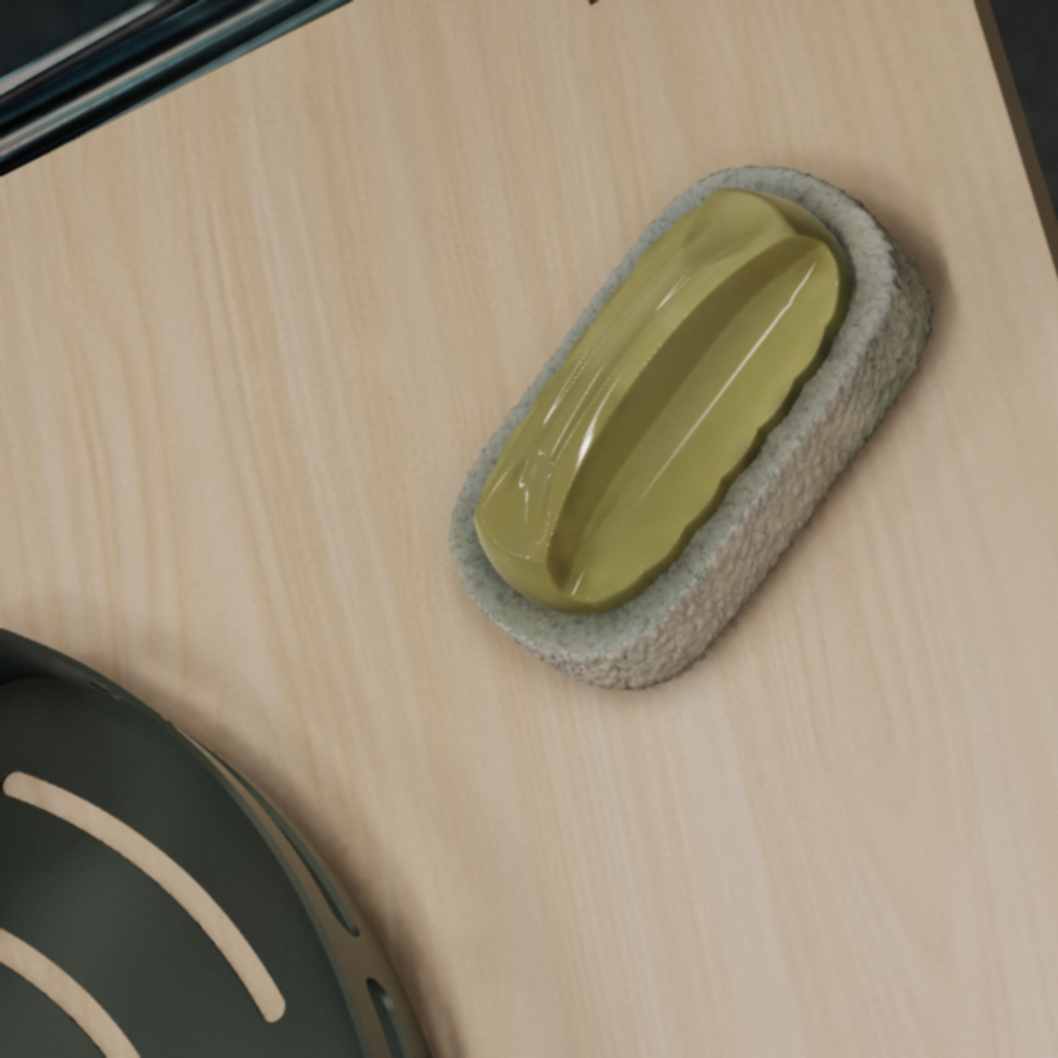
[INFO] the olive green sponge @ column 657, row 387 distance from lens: 86.1 cm
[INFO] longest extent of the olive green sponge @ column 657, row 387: 13.5 cm
